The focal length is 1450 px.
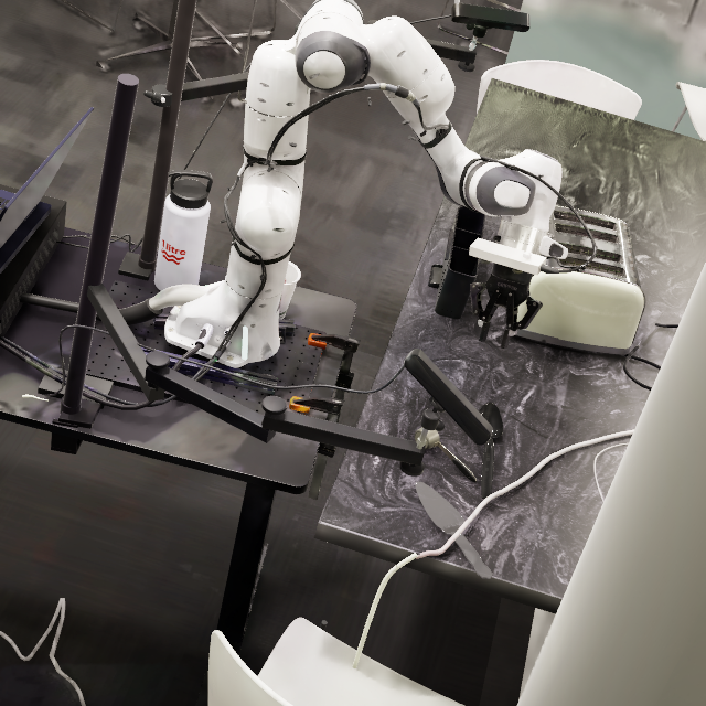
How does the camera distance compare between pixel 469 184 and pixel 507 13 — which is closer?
pixel 469 184

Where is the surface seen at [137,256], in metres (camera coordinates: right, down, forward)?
(-0.454, -0.203, 3.054)

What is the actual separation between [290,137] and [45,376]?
0.65 meters

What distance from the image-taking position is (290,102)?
2.46 metres

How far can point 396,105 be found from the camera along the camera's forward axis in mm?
2460

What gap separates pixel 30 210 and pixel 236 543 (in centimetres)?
83.7

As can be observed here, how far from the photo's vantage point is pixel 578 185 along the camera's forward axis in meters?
3.51

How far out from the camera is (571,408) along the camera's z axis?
2.81 m

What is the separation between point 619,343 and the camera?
2951 mm

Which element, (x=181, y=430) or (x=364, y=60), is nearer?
(x=364, y=60)

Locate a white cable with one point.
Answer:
(463, 525)

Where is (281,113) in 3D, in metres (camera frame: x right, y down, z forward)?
(-0.121, -0.408, 2.469)

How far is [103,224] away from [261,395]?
561 millimetres

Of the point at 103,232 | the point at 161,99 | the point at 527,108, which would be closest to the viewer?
the point at 103,232

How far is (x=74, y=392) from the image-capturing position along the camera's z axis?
8.531ft

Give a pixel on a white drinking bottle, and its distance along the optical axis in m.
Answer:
[175, 237], 2.894 m

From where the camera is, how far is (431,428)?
7.022ft

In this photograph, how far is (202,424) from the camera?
2.70m

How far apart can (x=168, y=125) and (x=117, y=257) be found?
36.4 centimetres

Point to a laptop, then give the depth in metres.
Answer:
(29, 215), 2.917 metres
